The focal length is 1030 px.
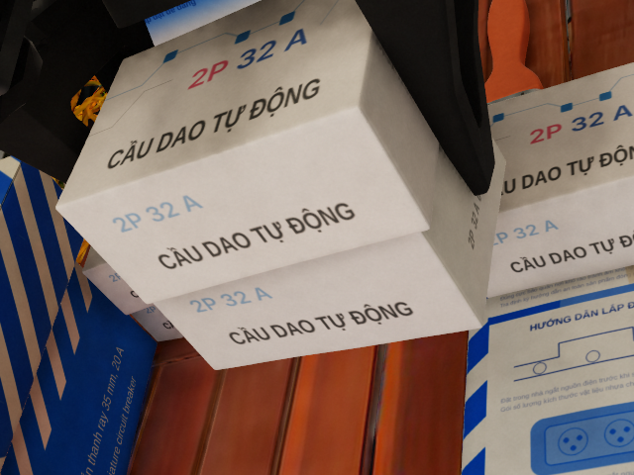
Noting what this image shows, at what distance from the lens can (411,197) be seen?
0.21 meters

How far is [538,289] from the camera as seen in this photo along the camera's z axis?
1.042ft

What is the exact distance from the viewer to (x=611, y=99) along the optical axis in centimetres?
30.7

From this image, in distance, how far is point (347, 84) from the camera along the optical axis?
0.20 meters

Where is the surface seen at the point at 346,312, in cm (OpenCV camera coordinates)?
(0.7, 1.7, 24.1)

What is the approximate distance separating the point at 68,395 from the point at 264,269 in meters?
0.26

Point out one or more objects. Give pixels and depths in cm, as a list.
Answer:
- breaker box (307, 111): 20.0 cm

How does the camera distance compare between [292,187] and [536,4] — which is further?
[536,4]

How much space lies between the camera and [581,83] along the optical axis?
320 millimetres

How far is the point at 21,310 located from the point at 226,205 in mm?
219

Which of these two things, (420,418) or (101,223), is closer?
(101,223)

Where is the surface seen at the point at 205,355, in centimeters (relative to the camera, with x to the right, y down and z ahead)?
(-2.9, 3.1, 26.7)

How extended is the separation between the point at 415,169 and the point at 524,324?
11.5cm

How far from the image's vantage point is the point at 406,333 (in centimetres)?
24.3

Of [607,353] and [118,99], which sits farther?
[607,353]

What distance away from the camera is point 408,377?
0.43 metres

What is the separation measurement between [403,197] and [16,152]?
0.10 meters

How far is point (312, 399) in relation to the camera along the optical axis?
0.45 m
